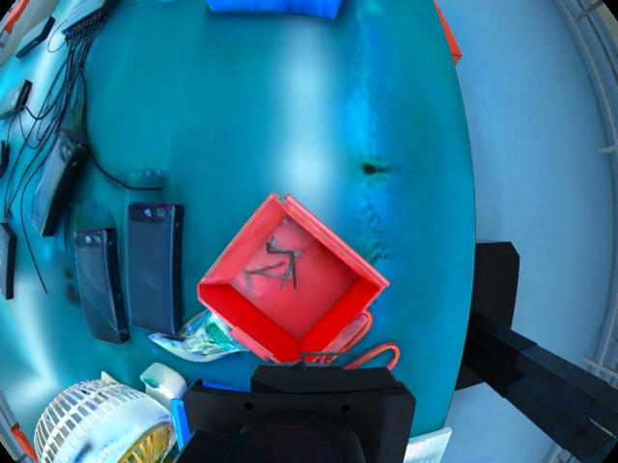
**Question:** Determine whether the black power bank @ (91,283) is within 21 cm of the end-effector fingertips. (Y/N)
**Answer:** N

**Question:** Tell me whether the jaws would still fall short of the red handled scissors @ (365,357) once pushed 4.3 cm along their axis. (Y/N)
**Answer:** Y

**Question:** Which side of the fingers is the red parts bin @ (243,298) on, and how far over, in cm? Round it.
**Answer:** Left: 6 cm

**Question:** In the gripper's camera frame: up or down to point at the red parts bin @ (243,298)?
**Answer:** Up

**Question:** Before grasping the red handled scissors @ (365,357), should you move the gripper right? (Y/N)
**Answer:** Y

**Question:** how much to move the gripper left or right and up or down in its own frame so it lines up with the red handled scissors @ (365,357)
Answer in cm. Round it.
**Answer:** Right: 7 cm and down: 3 cm

